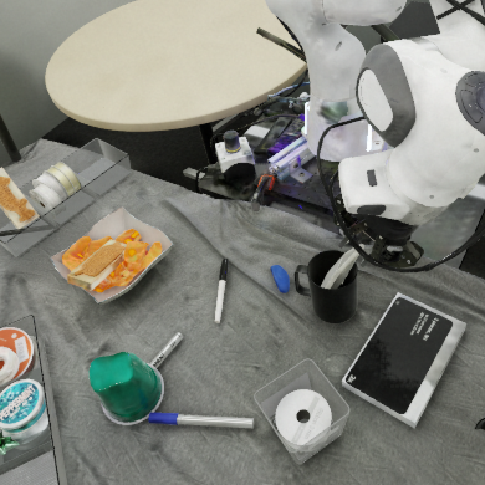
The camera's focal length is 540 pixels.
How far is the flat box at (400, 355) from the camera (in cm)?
80.3
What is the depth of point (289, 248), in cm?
105.9
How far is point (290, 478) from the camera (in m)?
0.75
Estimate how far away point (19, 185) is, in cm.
131.4
